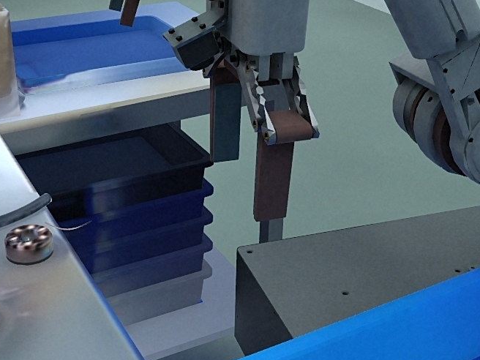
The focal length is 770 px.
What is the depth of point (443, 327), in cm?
65.7
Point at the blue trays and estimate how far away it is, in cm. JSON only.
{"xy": [110, 251], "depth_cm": 150.4}
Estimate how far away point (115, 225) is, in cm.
148.8
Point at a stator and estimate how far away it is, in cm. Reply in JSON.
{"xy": [17, 242], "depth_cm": 57.7}
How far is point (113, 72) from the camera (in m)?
1.340
